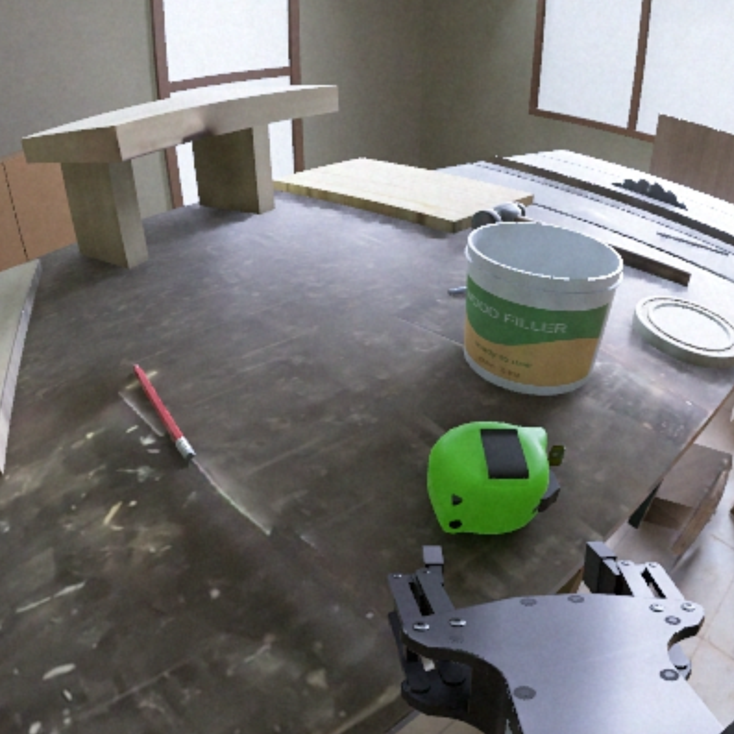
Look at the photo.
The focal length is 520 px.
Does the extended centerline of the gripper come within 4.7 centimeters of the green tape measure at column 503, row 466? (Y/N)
Y
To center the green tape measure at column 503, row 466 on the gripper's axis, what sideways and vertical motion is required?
0.4 centimeters right and 2.9 centimeters up
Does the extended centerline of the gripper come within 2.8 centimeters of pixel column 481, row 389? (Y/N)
N
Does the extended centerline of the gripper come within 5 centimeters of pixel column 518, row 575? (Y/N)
Y
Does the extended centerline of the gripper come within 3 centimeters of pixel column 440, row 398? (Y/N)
N
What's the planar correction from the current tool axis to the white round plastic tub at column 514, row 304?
2.5 centimeters right and 11.4 centimeters up
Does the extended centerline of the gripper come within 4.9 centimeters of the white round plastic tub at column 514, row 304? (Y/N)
N
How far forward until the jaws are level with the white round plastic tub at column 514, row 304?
13.0 centimeters
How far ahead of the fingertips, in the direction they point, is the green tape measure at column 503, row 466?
5.0 centimeters
